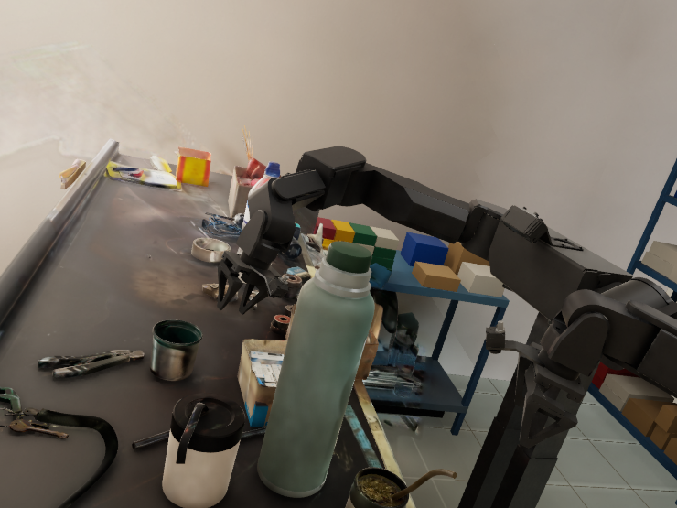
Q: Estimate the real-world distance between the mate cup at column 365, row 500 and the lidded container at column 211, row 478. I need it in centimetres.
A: 17.8 centimeters
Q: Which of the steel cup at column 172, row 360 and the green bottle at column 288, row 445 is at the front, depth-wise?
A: The green bottle
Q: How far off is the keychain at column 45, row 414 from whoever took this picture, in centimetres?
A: 75.3 centimeters
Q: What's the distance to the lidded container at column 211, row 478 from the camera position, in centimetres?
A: 66.5 centimeters
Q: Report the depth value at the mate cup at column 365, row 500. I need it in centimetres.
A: 65.8 centimeters
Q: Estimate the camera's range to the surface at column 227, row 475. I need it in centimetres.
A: 68.5 centimeters
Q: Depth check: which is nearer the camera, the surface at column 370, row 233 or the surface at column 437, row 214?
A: The surface at column 437, row 214
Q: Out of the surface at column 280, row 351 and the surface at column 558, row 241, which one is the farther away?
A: The surface at column 558, row 241
